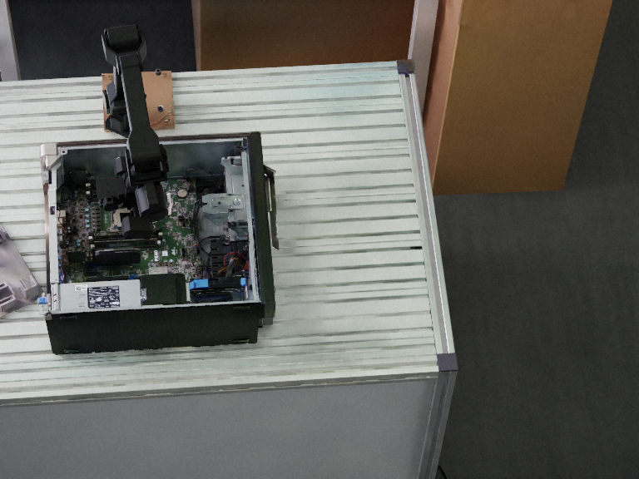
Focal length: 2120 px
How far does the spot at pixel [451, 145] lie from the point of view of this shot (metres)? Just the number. 5.45
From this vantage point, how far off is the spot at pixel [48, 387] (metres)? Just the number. 4.37
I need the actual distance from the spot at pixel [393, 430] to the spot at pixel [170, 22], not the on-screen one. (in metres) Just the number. 1.69
